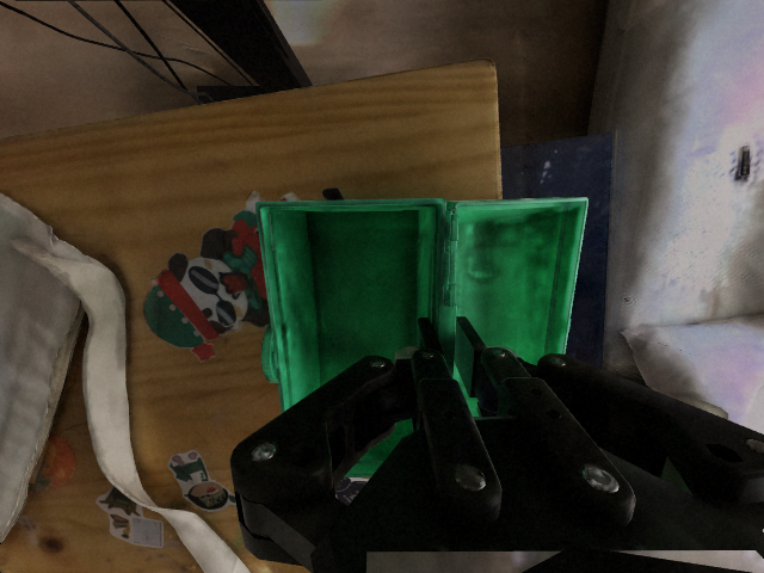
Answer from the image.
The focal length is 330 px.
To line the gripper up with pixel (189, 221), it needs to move 153 mm to the left.
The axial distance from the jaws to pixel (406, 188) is 61 mm.
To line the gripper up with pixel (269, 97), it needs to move 96 mm to the left.
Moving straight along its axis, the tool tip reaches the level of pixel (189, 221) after 62 mm.
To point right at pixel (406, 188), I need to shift 15 mm to the left and 71 mm up.
